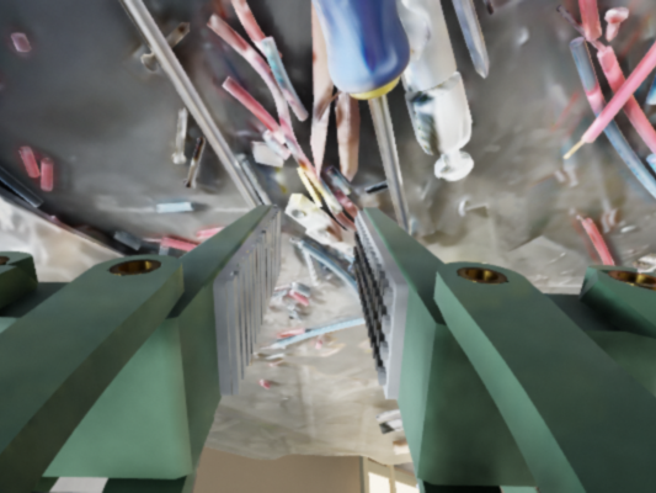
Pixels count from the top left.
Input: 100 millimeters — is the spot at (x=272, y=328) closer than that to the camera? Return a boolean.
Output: false
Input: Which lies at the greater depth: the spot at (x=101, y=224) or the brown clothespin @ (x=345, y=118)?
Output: spot at (x=101, y=224)
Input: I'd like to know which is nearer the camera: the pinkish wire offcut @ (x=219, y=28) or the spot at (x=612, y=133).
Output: pinkish wire offcut @ (x=219, y=28)
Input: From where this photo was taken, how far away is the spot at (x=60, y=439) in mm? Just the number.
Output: 23
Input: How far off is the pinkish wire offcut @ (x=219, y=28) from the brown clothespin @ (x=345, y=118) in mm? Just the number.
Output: 43
